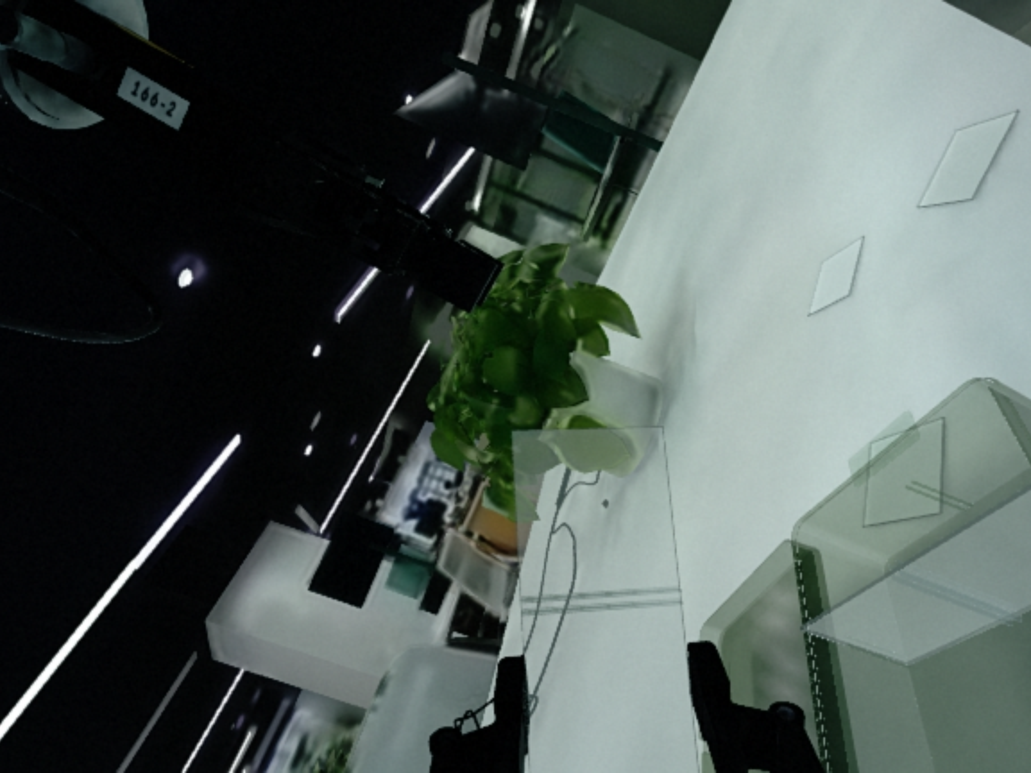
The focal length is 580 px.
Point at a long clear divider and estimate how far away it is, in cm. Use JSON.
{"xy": [618, 539], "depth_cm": 17.9}
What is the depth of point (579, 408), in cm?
70.9
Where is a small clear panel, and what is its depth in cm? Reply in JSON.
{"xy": [953, 174], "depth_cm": 33.7}
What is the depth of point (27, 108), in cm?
18.1
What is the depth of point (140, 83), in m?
0.17
